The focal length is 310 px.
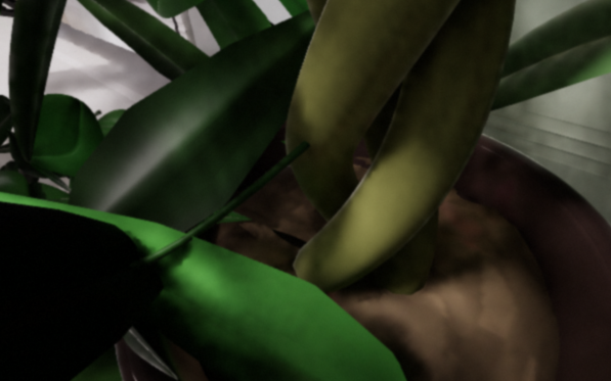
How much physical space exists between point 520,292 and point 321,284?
83 mm

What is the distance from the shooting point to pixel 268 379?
102 mm

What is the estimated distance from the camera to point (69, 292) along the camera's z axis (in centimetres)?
6.6

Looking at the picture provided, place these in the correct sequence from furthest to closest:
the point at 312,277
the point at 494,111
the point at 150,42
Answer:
the point at 494,111, the point at 150,42, the point at 312,277

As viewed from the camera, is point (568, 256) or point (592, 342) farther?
point (568, 256)

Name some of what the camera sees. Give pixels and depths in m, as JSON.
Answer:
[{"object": "big-leaved green plant", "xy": [126, 256], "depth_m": 0.086}]

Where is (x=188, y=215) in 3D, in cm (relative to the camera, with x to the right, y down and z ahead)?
(-3.7, 0.8, 9.8)

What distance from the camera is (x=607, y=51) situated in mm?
83

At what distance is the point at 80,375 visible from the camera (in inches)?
8.97

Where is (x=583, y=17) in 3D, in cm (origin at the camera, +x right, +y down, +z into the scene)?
(8.9, -5.5, 10.2)

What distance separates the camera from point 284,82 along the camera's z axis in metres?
0.101

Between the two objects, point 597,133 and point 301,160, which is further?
point 597,133

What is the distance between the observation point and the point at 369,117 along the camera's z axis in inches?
3.15

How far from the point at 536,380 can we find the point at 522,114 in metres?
0.226

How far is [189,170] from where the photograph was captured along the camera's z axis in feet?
0.320

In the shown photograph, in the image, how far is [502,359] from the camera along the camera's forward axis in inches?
4.46

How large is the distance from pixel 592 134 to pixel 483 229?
0.165 metres

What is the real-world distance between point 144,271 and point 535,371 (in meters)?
0.131
